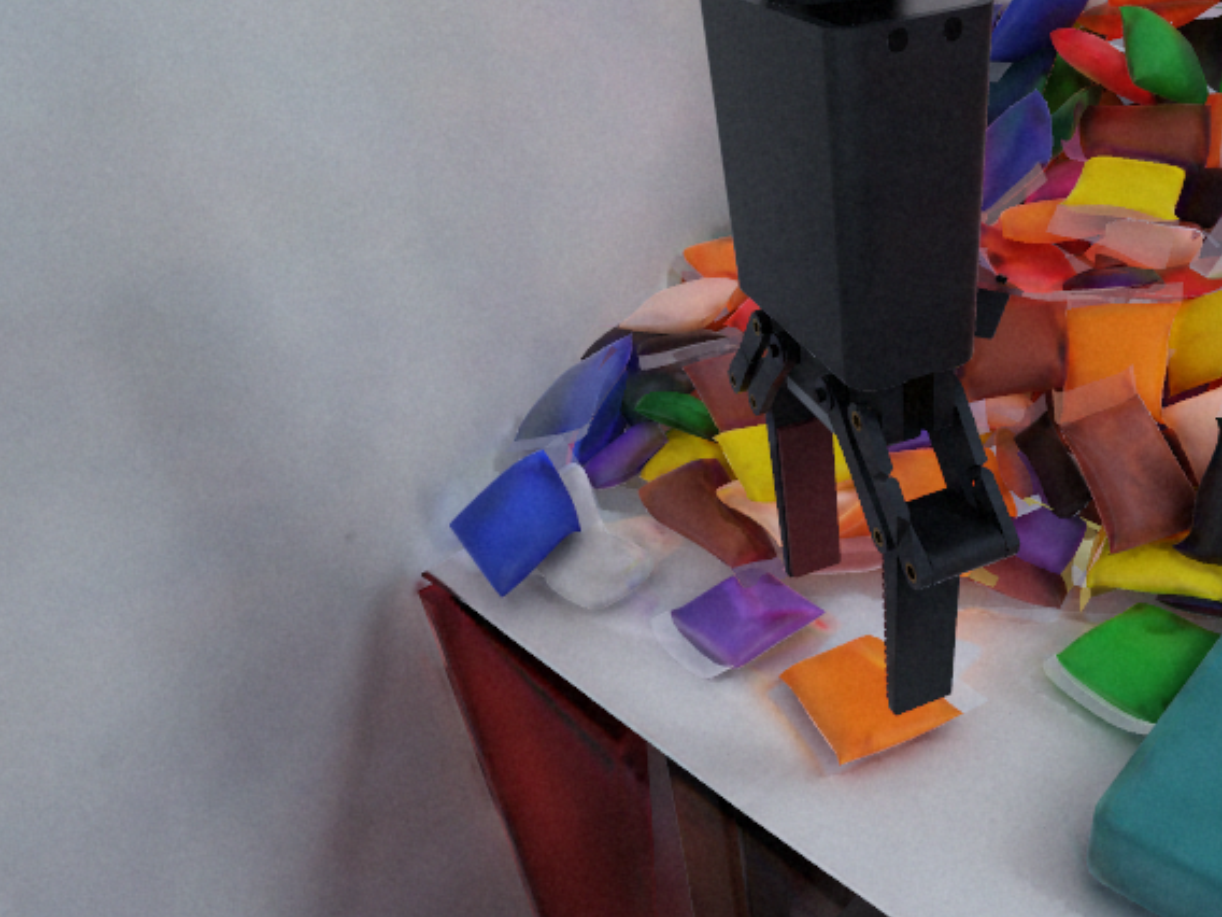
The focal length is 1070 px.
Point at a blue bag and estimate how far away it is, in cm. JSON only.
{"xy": [506, 547], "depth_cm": 49.5}
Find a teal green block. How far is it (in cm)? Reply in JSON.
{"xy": [1216, 819], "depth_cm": 34.1}
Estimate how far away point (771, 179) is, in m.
0.30
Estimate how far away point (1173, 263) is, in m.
0.51
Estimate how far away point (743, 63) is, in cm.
29.1
